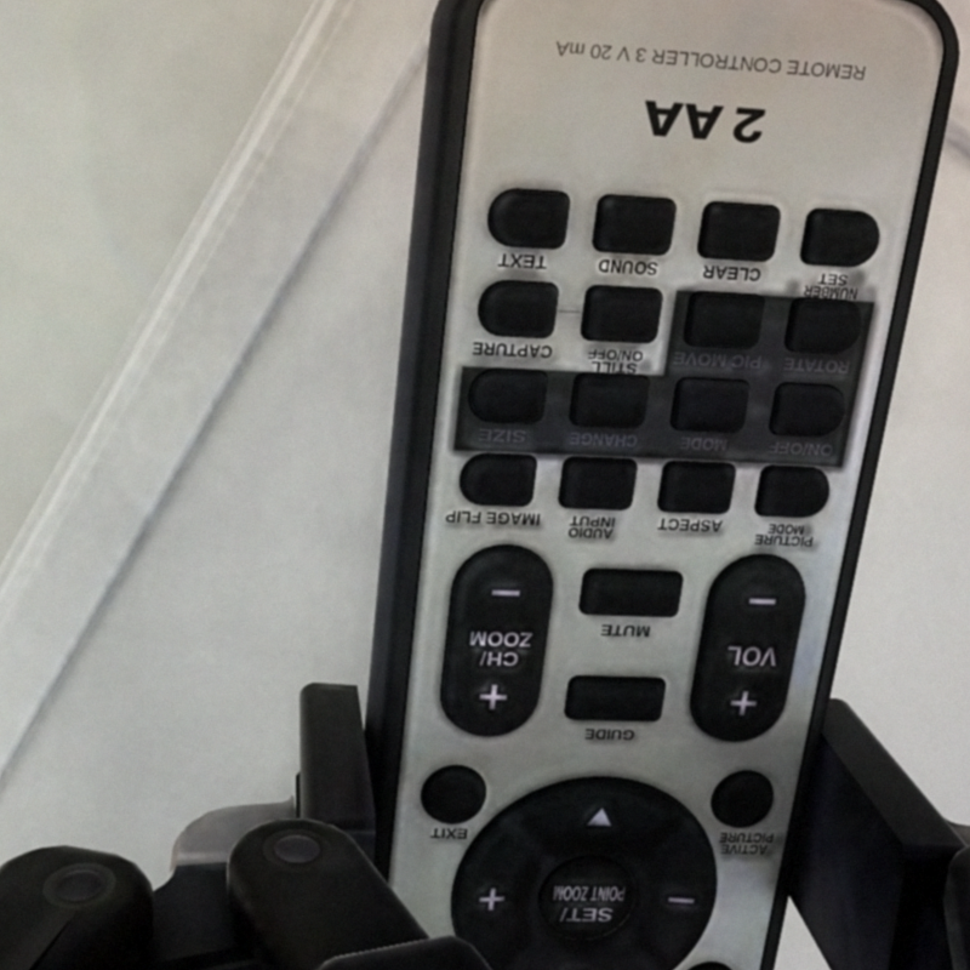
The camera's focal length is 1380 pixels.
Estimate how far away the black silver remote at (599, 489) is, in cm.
14.7
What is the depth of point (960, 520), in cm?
22.2
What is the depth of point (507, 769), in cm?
14.9
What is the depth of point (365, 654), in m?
0.213
